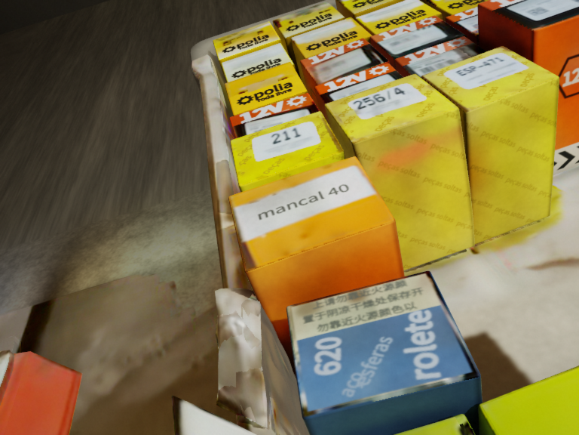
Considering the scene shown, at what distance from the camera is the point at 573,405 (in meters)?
0.164

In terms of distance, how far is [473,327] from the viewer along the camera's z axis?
0.291 m

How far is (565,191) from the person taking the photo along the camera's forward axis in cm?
35.3

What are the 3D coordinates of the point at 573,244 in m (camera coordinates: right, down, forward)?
(0.170, 0.016, 0.317)

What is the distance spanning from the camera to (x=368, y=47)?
0.398 meters

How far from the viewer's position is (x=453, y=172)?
29.1cm

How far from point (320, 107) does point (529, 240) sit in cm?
16.1

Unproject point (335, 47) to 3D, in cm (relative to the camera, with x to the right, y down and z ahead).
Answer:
(3.6, -13.2, 41.3)

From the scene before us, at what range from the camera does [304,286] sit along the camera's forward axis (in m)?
0.221

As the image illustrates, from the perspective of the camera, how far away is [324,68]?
0.391 meters

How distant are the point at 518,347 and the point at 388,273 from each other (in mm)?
98

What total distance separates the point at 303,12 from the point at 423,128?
26.5 centimetres

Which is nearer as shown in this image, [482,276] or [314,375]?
[314,375]

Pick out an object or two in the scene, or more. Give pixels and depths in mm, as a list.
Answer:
- yellow box (507, 144): 293 mm

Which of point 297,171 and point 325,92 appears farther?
point 325,92

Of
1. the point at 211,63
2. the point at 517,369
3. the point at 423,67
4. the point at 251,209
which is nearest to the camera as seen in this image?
the point at 251,209

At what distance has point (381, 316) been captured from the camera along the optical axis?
7.67 inches

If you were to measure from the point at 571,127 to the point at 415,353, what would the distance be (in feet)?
0.800
